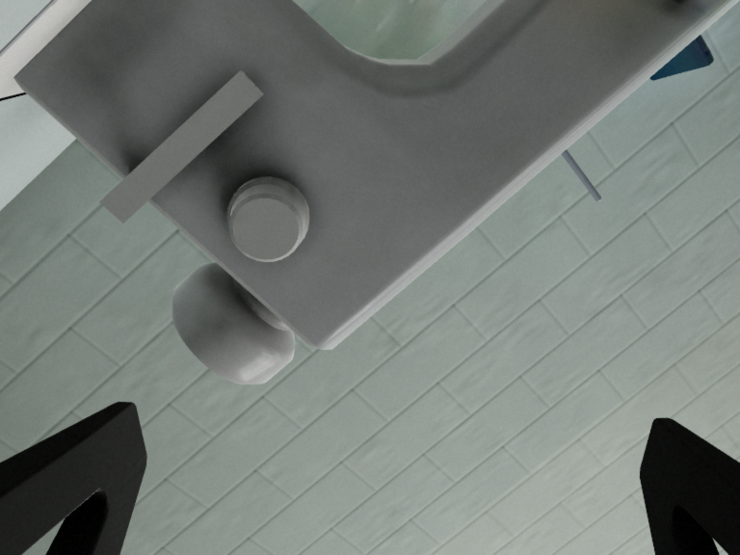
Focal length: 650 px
[INFO] the spot at pixel (359,287) lateral position vs fingertips: 1.3 inches left
[INFO] the spot at pixel (164,22) lateral position vs fingertips: 4.6 inches left
[INFO] the spot at pixel (330,135) lateral position vs fingertips: 1.7 inches left
[INFO] required vertical end effector shift to the spot at pixel (164,22), wrist frame: 1.4 inches up
